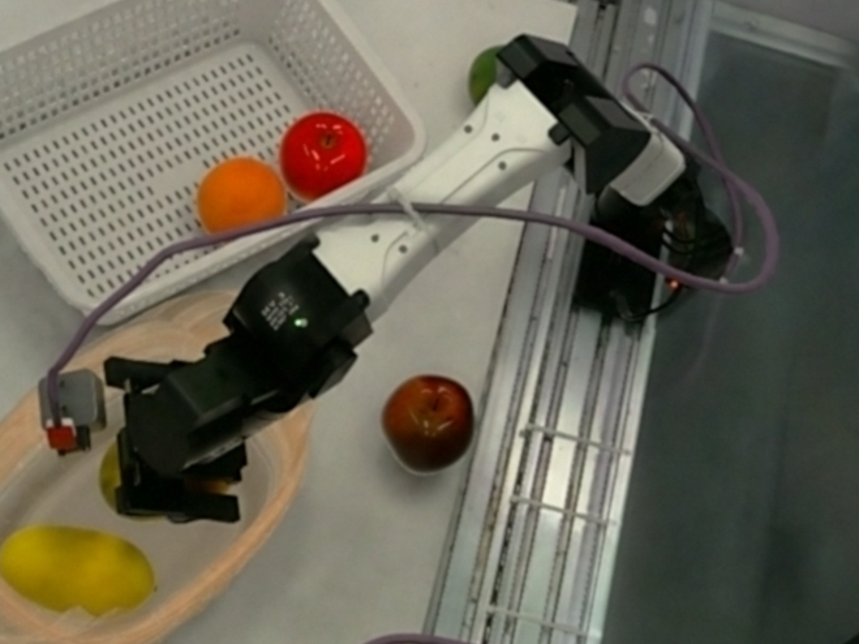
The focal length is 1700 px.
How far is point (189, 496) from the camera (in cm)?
124.7
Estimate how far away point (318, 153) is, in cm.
145.4
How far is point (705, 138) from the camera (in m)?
1.551
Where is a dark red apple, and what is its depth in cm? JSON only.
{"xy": [436, 412], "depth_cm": 136.2}
